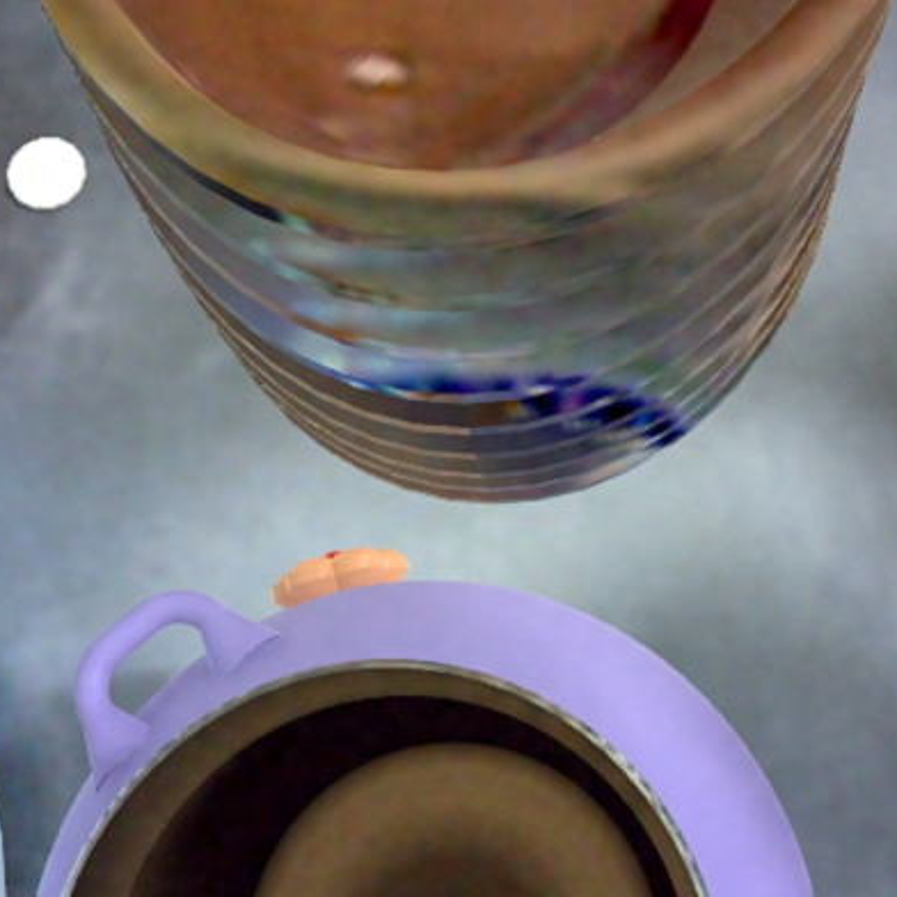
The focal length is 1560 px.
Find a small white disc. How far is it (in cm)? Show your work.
Position in the image: (49, 165)
Edge pixels: (19, 201), (74, 146)
Size in the image = √((74 - 19)² + (201 - 146)²) = 78 px
Real size ≈ 1.6 cm
Distance from the camera = focal length × real size / size in the image = 1560 × 1.6 / 78 = 32.0 cm
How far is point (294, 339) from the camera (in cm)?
20.3
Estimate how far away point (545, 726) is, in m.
0.17
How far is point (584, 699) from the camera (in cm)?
18.4
